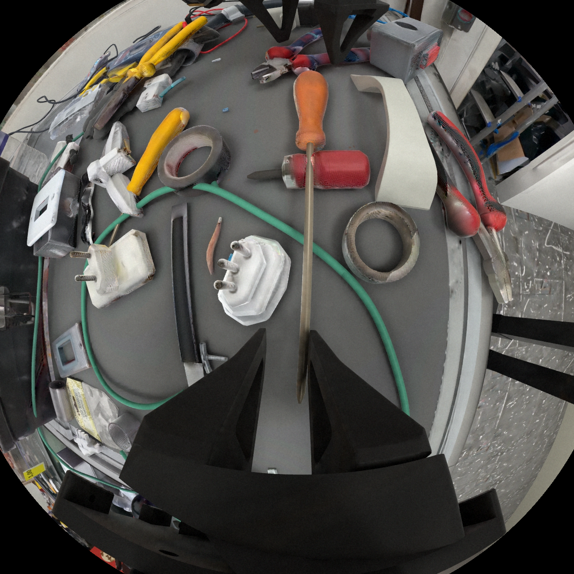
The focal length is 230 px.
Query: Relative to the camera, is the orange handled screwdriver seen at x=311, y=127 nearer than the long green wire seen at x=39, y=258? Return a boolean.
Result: True
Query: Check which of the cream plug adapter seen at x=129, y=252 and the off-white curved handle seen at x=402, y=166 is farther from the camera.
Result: The cream plug adapter
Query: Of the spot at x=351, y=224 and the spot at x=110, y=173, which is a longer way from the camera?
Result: The spot at x=110, y=173
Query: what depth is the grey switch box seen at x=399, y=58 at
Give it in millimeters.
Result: ~112 mm
